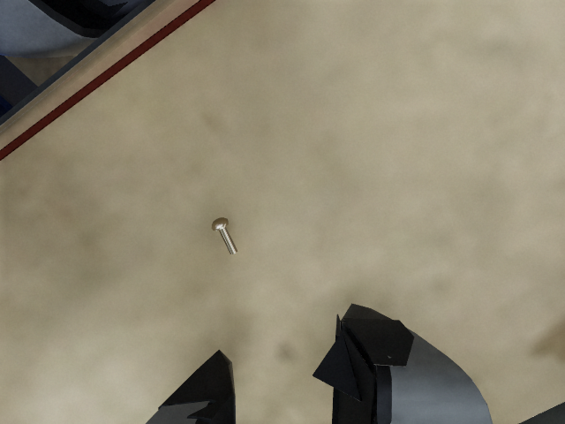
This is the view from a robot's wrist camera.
(1) Guess how far the stray screw at pixel 220,223 is from the lens.
Solution: 0.170 m
(2) Is the point at 480,168 at less than 0.35 m from the camera?
Solution: yes
(3) In the actual world, the point at 320,148 is how far from the stray screw at pixel 220,223?
Solution: 0.034 m
(4) Give me the range from the camera to the point at 375,184.
Solution: 0.168 m
(5) Along the viewing direction, how far away is the point at 176,102?
Solution: 0.163 m
(6) How far does the camera sit from the point at 379,115?
Solution: 0.161 m
